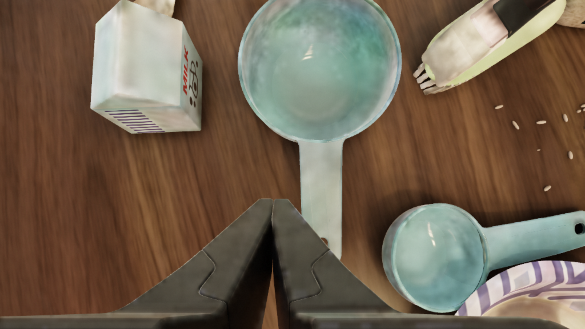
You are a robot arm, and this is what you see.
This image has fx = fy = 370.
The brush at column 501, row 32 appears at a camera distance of 7.9 in.
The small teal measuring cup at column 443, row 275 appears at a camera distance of 9.2 in.
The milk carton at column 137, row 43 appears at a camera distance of 7.5 in.
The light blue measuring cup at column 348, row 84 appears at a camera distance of 10.0 in.
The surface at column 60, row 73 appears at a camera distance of 10.3 in.
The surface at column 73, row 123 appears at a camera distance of 10.1 in.
